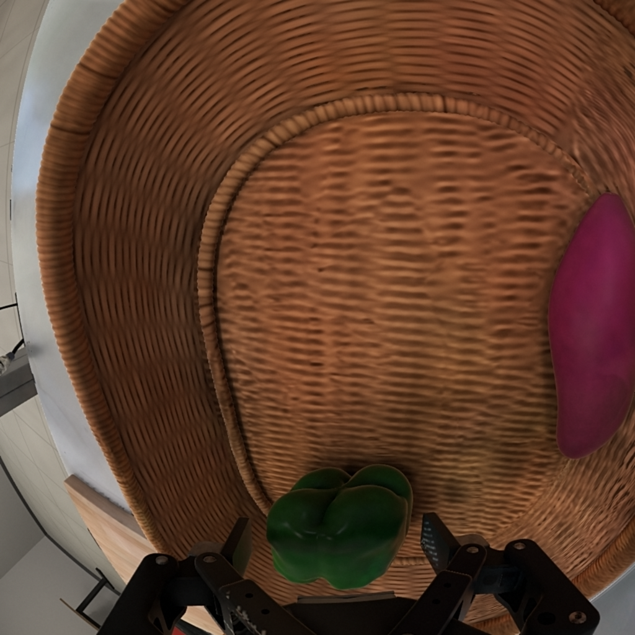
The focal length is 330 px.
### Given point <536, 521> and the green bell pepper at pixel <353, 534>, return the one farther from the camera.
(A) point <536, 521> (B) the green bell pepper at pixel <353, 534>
(A) point <536, 521>

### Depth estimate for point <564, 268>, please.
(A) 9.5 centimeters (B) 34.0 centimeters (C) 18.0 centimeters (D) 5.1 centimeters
(A) 9.5 centimeters

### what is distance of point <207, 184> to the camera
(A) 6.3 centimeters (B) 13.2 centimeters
(B) 13.2 centimeters

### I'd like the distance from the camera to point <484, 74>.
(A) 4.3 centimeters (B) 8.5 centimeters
(B) 8.5 centimeters

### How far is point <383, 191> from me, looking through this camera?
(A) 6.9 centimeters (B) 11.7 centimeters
(B) 11.7 centimeters

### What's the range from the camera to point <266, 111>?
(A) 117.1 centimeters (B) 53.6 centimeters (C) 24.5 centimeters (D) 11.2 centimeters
(D) 11.2 centimeters

